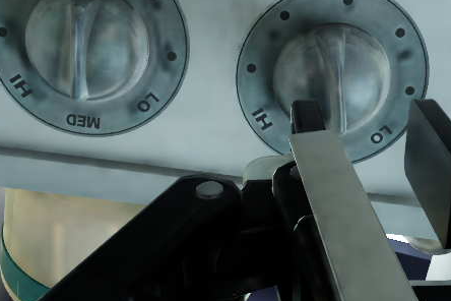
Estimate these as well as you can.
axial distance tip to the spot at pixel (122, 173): 1.1 in
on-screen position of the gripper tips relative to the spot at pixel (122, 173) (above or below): above
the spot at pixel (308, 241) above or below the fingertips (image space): below
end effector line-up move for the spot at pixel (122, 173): 2.7 in to the left; 1.0 in down
